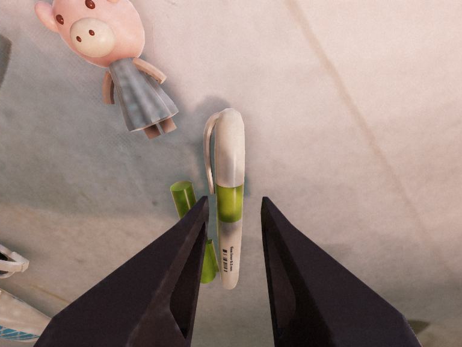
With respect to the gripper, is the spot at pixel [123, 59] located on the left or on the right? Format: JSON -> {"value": "left"}
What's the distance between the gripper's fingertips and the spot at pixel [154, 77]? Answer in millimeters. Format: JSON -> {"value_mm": 76}
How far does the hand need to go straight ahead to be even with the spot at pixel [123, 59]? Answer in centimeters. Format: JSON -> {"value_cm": 0.9}
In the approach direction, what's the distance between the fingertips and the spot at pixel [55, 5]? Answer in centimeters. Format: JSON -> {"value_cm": 0.5}
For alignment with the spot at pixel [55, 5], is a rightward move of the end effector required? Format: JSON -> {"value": false}
